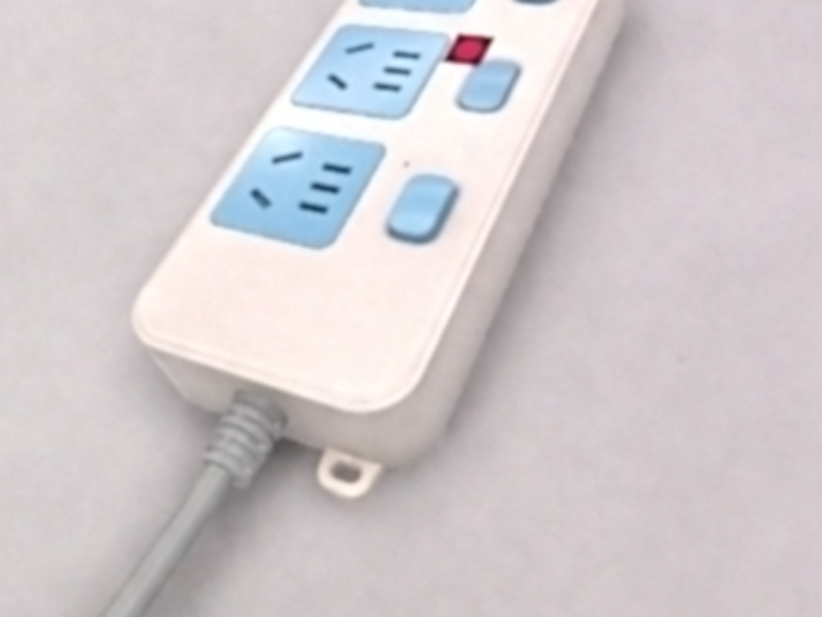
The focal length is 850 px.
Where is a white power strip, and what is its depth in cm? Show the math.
Location: (398, 181)
Opposite edges: (254, 129), (523, 247)
Size in the image = sqrt((523 - 254)^2 + (247 - 129)^2) = 294 px
True size ≈ 7.5 cm
Depth = focal length * true size / size in the image = 850 * 7.5 / 294 = 21.7 cm
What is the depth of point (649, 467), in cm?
17.2
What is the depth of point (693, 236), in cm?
20.4
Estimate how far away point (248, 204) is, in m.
0.20
